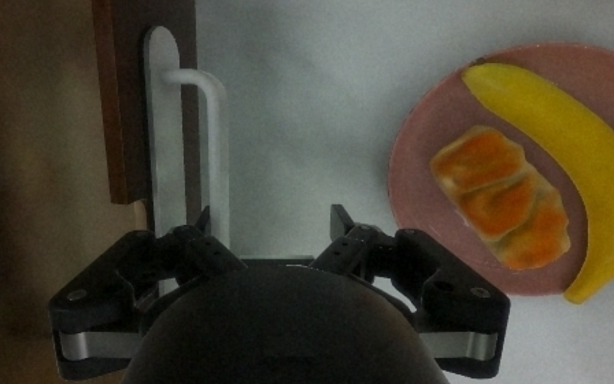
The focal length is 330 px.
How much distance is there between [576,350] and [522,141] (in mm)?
199

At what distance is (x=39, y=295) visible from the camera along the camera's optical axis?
0.272 meters

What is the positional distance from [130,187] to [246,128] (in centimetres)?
19.1

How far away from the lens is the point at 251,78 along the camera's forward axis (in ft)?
1.018

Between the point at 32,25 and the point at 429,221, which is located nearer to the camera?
the point at 32,25

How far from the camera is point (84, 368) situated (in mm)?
96

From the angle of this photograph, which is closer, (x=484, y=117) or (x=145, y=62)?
(x=145, y=62)

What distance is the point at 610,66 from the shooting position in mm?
252

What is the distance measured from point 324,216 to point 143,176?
20.9cm

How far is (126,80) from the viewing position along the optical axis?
135 mm

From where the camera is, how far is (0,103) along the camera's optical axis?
22.5 centimetres

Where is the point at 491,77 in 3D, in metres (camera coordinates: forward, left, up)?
(0.246, -0.127, 0.083)

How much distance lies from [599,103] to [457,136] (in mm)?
97

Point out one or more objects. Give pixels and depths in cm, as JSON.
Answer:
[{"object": "yellow banana", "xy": [596, 148], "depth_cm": 25.2}]

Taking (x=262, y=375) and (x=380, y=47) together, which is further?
(x=380, y=47)

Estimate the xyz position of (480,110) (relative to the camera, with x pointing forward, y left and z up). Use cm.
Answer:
(28.7, -13.8, 6.9)

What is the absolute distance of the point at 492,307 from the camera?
0.106m

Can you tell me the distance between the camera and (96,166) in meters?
0.228
